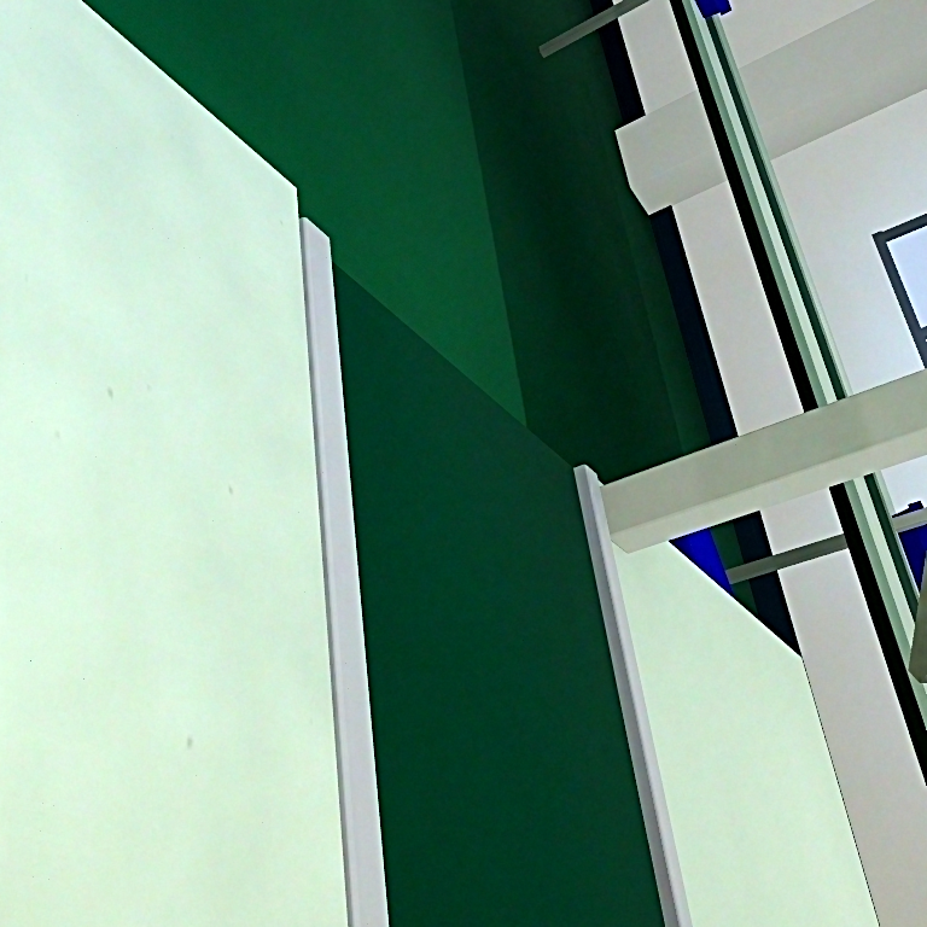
Looking through the wrist camera, do I go up or down to face point <56, 619> head-on?

The answer is down.

How far is point <97, 923> displaced sideways from the gripper fingers? No need to be exact.

It comes to 8 centimeters to the left.

What distance is point <331, 870> from the robot's fingertips? No need to be exact.

It measures 31 centimeters.

